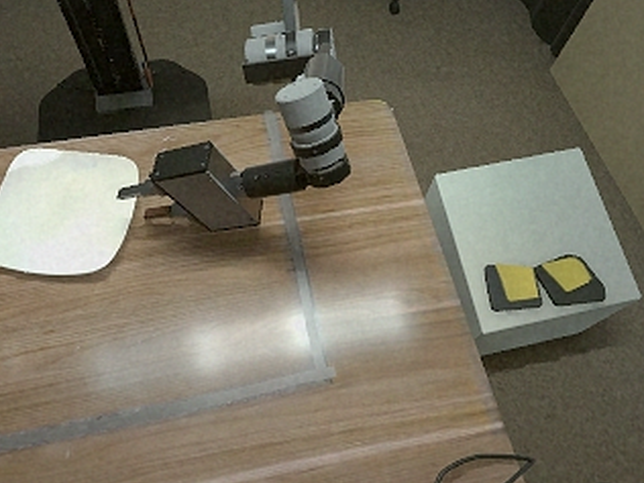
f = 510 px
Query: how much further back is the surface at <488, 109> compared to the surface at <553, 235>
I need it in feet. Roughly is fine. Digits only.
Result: 2
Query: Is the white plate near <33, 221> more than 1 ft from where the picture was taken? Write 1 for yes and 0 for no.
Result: 1
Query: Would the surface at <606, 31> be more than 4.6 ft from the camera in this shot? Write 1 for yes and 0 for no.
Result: 1
